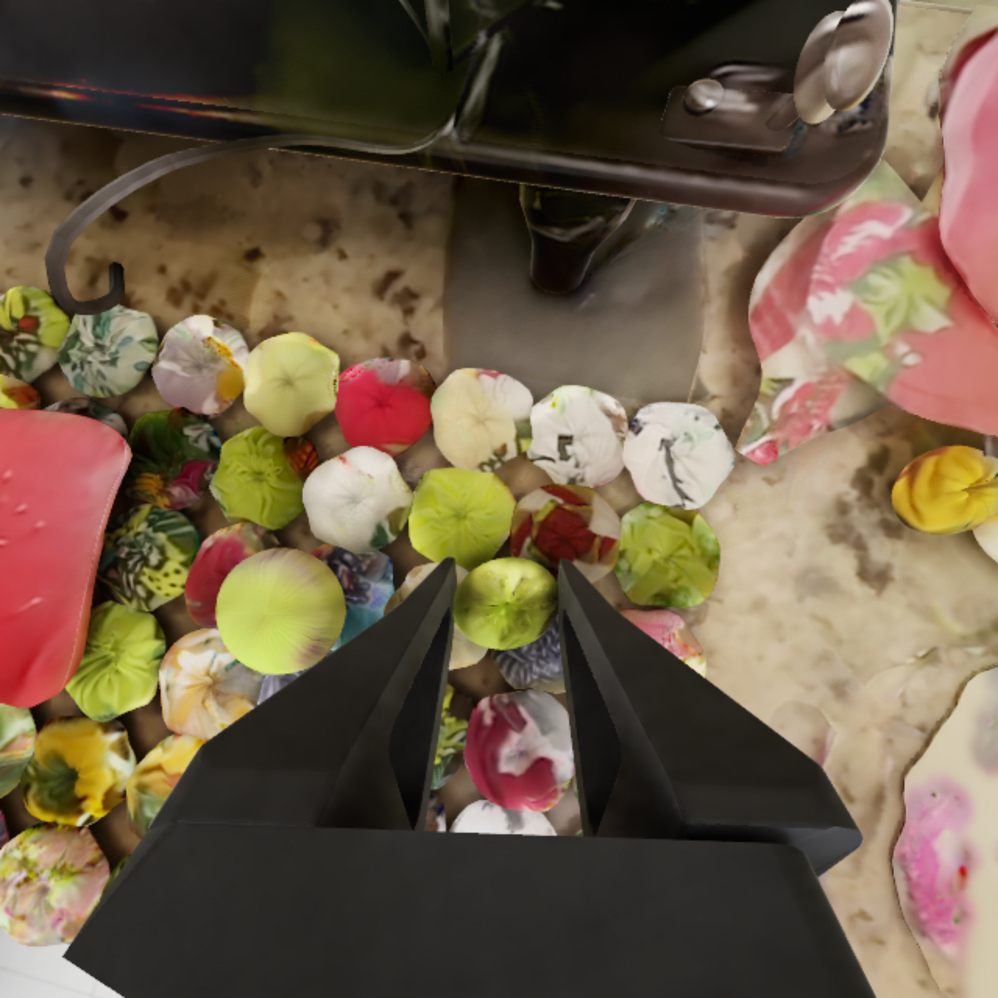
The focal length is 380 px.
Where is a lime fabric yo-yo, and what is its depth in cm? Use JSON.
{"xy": [265, 632], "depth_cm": 10.3}
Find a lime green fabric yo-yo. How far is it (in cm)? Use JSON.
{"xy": [520, 593], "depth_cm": 10.9}
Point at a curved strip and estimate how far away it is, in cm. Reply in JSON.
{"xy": [116, 268], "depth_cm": 5.1}
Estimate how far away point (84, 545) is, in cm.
11.2
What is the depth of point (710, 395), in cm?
13.8
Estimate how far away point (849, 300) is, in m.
0.119
